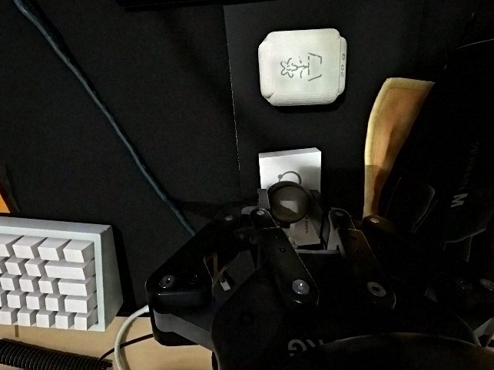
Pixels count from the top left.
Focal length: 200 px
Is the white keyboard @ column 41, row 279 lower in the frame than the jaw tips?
Yes.
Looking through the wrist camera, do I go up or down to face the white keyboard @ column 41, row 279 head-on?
Down.
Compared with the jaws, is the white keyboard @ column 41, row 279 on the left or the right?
Left.
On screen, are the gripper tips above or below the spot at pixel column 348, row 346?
Above.
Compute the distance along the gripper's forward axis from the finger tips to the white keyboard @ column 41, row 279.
About 0.2 inches.
